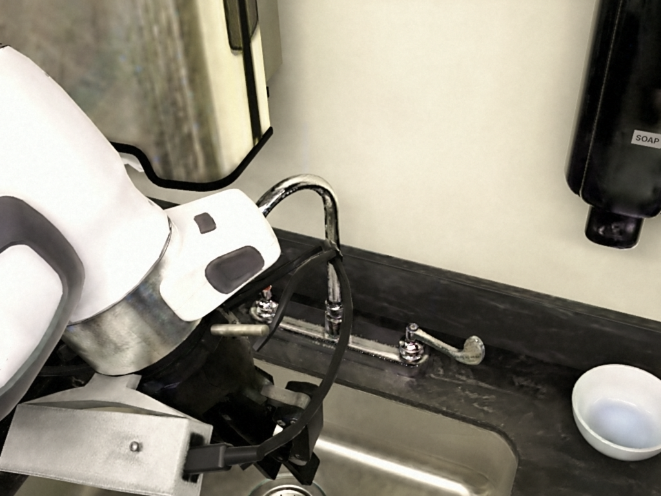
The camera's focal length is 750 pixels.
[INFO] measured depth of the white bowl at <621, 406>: 35.0in
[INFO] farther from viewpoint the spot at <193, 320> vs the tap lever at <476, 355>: the tap lever at <476, 355>
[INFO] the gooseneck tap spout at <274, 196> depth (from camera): 29.4in
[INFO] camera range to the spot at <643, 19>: 21.4in
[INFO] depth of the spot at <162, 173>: 27.9in
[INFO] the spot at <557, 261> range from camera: 33.9in
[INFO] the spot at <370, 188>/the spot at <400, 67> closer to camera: the spot at <400, 67>
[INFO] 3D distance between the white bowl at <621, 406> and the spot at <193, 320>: 26.0in
